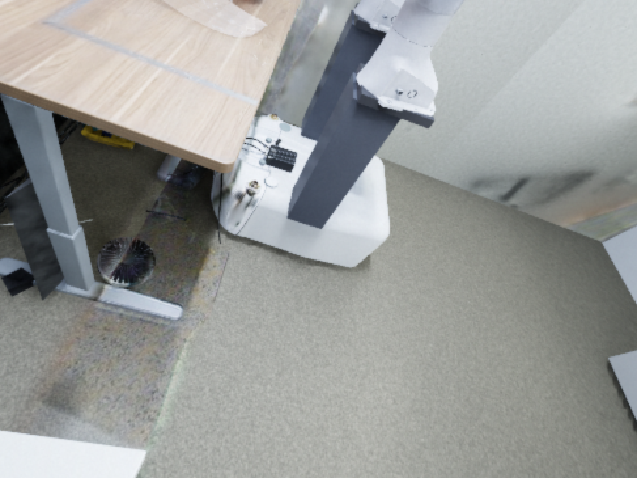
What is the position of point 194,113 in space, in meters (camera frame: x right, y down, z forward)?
(-0.245, -0.242, 0.599)

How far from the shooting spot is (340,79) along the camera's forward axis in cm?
133.8

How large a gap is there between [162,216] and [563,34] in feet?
6.62

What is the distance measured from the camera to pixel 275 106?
209.1cm

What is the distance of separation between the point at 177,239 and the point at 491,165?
6.546 feet

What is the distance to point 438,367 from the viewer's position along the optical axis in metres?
1.60

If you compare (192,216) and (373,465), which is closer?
(373,465)

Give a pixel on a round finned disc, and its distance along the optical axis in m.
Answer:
[132,256], 1.182 m

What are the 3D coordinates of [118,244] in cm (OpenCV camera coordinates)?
(-80.3, 1.9, 120.3)

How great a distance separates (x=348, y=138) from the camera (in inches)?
38.18

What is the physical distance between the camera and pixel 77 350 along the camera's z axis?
998mm

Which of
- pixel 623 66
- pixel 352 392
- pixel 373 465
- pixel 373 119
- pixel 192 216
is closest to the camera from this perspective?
pixel 373 119

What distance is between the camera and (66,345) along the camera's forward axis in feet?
3.25

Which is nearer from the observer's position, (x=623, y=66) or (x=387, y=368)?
(x=387, y=368)

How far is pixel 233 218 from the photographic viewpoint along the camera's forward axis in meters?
1.36

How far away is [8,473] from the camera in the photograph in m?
0.66

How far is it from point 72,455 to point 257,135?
1260mm

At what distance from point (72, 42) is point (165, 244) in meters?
0.89
